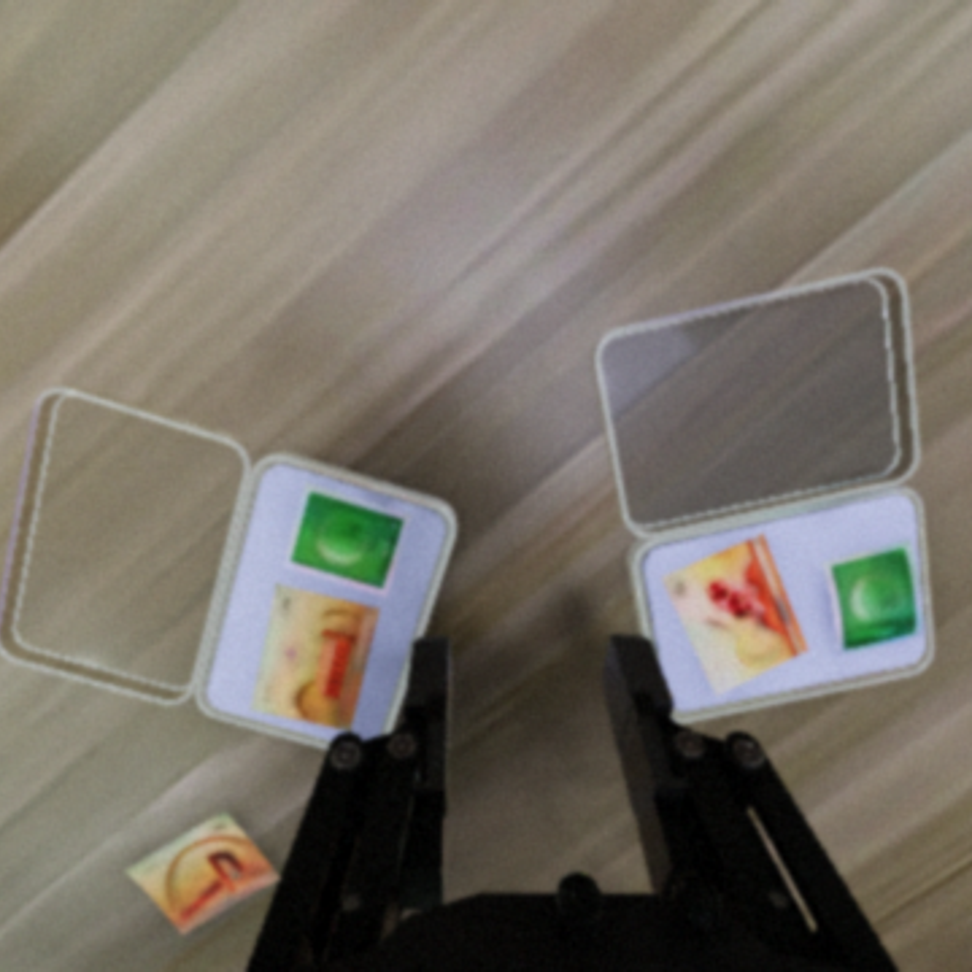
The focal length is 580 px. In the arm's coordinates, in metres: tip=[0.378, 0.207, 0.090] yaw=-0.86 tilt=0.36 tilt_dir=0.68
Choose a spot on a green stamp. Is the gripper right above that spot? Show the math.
Green stamp: at (333, 541)
Going straight down, the gripper lands at: (513, 594)
Offset right in the image ≈ -0.050 m
Offset up in the image ≈ 0.020 m
Image right, in the arm's axes = (cos(yaw), sin(yaw)) = (cos(-0.86), sin(-0.86)) = (0.652, -0.758)
Image up, in the arm's axes = (-sin(yaw), cos(yaw)) = (0.758, 0.652)
Move = offset right * image right + offset up * image up = -0.050 * (0.652, -0.758) + 0.020 * (0.758, 0.652) = (-0.017, 0.051) m
Target = tip + move = (0.378, 0.207) + (-0.017, 0.051) = (0.361, 0.258) m
Length of the move = sqrt((-0.017)^2 + 0.051^2) = 0.054 m
Lined up (within 0.02 m)? 0.054 >= 0.02, so no
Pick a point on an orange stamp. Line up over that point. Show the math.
Orange stamp: at (330, 635)
Going straight down, the gripper lands at: (513, 594)
Offset right in the image ≈ -0.053 m
Offset up in the image ≈ -0.009 m
Image right, in the arm's axes = (cos(yaw), sin(yaw)) = (cos(-0.86), sin(-0.86)) = (0.652, -0.758)
Image up, in the arm's axes = (-sin(yaw), cos(yaw)) = (0.758, 0.652)
Move = offset right * image right + offset up * image up = -0.053 * (0.652, -0.758) + (-0.009) * (0.758, 0.652) = (-0.041, 0.034) m
Target = tip + move = (0.378, 0.207) + (-0.041, 0.034) = (0.337, 0.241) m
Length of the move = sqrt((-0.041)^2 + 0.034^2) = 0.053 m
Lined up before the move (within 0.02 m)? 0.053 >= 0.02, so no
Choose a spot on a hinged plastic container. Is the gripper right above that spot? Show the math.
Hinged plastic container: at (166, 598)
Going straight down, the gripper lands at: (513, 594)
Offset right in the image ≈ -0.101 m
Offset up in the image ≈ 0.000 m
Image right, in the arm's axes = (cos(yaw), sin(yaw)) = (cos(-0.86), sin(-0.86)) = (0.652, -0.758)
Image up, in the arm's axes = (-sin(yaw), cos(yaw)) = (0.758, 0.652)
Move = offset right * image right + offset up * image up = -0.101 * (0.652, -0.758) + 0.000 * (0.758, 0.652) = (-0.066, 0.077) m
Target = tip + move = (0.378, 0.207) + (-0.066, 0.077) = (0.312, 0.284) m
Length of the move = sqrt((-0.066)^2 + 0.077^2) = 0.101 m
Lined up (within 0.02 m)? 0.101 >= 0.02, so no
